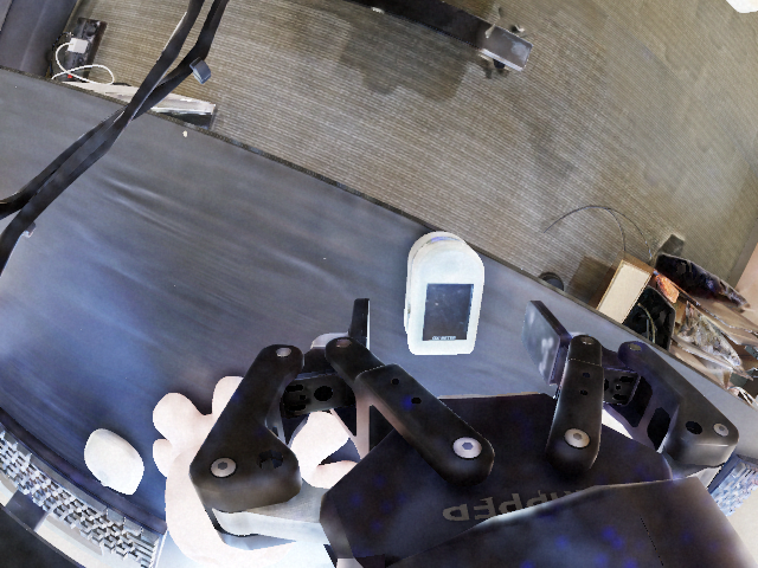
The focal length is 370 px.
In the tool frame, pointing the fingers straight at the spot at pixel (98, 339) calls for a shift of 25.1cm to the left and 5.1cm down.
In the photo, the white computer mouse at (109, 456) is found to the left of the gripper.
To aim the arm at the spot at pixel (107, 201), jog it 20.9cm to the left and 5.3cm up.
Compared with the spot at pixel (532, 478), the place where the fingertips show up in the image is higher.
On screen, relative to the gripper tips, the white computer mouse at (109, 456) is lower.
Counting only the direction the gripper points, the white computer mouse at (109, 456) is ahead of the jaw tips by 2.3cm.
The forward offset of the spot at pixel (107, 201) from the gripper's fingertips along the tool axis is 4.6cm.
